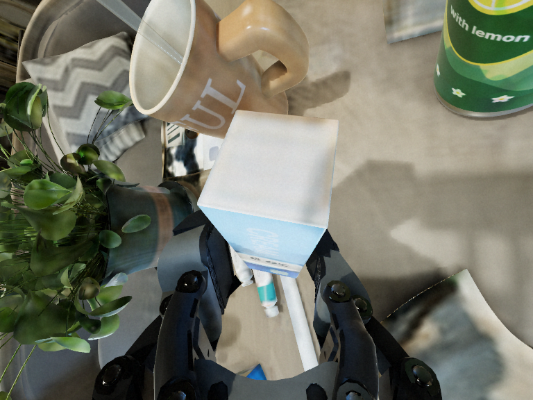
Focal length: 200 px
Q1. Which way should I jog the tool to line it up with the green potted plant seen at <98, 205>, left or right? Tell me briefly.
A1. The green potted plant seen at <98, 205>? left.

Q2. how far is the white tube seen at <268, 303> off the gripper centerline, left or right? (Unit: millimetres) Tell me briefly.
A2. My estimate is 1 millimetre to the left.

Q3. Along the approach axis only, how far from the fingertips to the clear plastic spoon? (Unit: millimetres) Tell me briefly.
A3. Around 108 millimetres to go.

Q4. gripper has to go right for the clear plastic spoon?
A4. no

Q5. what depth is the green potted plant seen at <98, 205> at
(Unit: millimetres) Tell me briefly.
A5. Its depth is about 243 millimetres.

